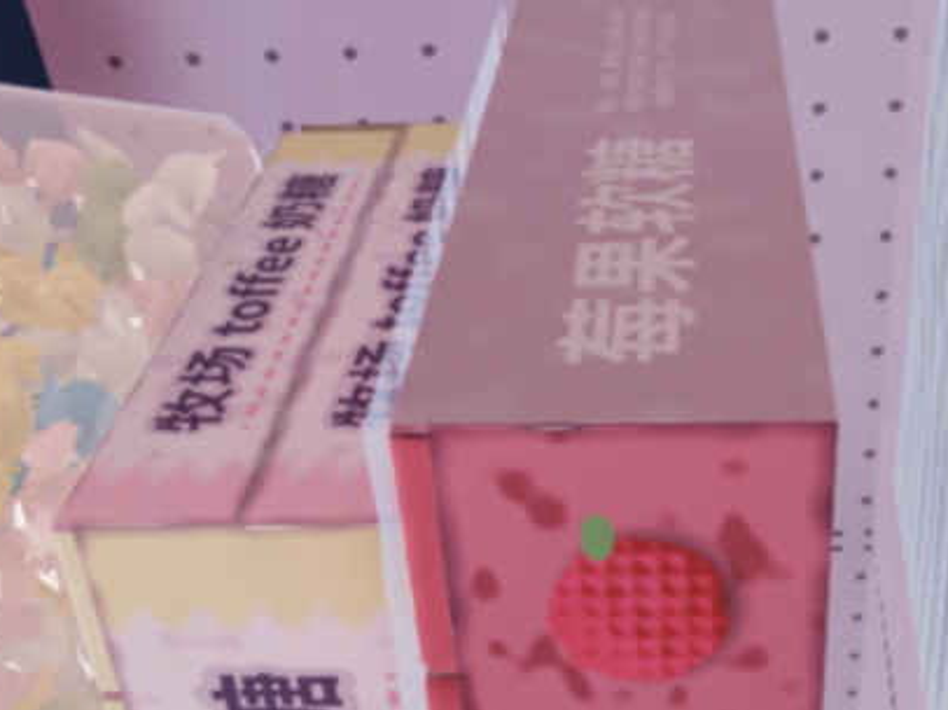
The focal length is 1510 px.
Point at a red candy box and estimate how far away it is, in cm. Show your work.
Pixel: (633, 442)
Endpoints: (369, 467), (835, 467)
Size in pixels = 835 - 369 = 466 px
Real size ~ 4.3 cm
Distance = focal length * real size / size in pixels = 1510 * 4.3 / 466 = 13.9 cm
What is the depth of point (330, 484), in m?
0.165
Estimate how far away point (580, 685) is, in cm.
14.4
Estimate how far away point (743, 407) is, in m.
0.129
